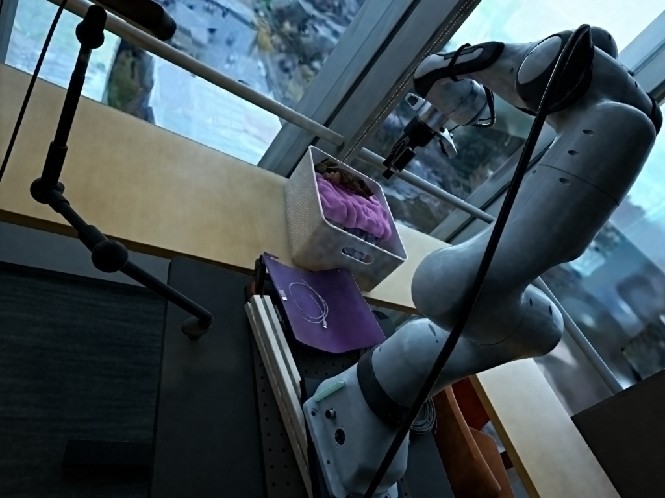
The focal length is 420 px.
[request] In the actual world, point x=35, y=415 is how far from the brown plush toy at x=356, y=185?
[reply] 1119 mm.
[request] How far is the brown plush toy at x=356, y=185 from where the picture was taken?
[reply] 1232 mm.
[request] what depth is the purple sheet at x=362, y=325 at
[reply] 967 mm.
